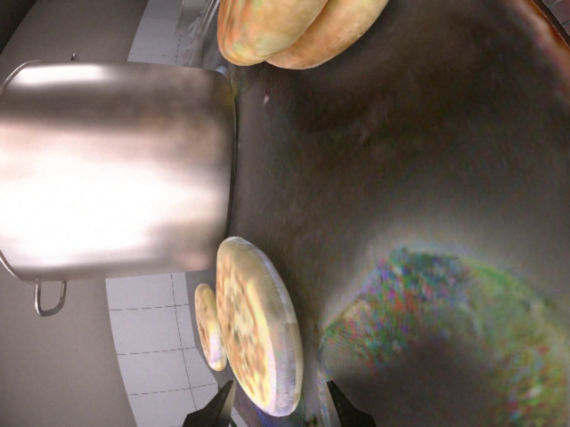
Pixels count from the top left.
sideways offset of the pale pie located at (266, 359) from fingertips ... left: 7 mm
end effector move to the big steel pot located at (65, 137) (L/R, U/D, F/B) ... left: 175 mm; up: 143 mm; forward: 50 mm
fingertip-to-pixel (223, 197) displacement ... left: 54 mm; up: 93 mm; forward: 127 mm
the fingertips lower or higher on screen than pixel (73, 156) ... lower
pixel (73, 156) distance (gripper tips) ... 217 mm
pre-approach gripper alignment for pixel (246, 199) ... left: 29 mm; up: 90 mm
